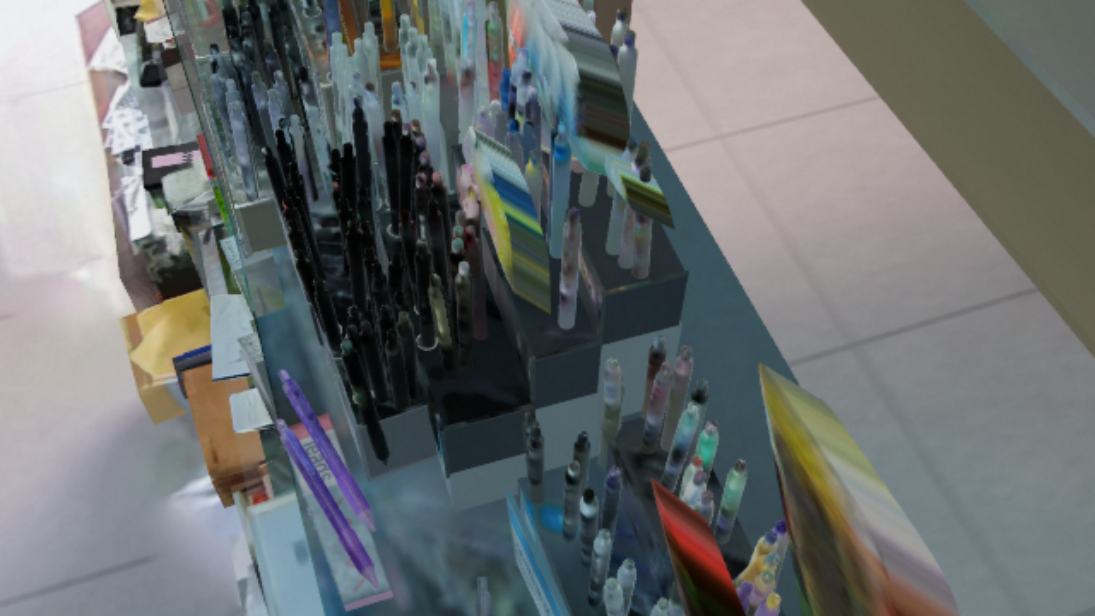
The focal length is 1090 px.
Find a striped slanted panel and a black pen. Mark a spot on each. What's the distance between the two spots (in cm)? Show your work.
Striped slanted panel: at (509, 214), depth ≈ 59.7 cm
Black pen: at (384, 409), depth ≈ 70.2 cm
Gap in the image plane ≈ 14.4 cm
Depth gap = 70.2 - 59.7 = 10.5 cm
Total distance = √(gap in the image plane² + depth gap²) = √(14.4² + 10.5²) = 17.8 cm
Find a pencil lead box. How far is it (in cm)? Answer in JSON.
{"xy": [346, 584], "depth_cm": 69.0}
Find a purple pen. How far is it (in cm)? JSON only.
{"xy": [358, 507], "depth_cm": 71.2}
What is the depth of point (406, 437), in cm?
72.2
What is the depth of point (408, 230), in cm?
63.0
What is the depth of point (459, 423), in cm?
64.6
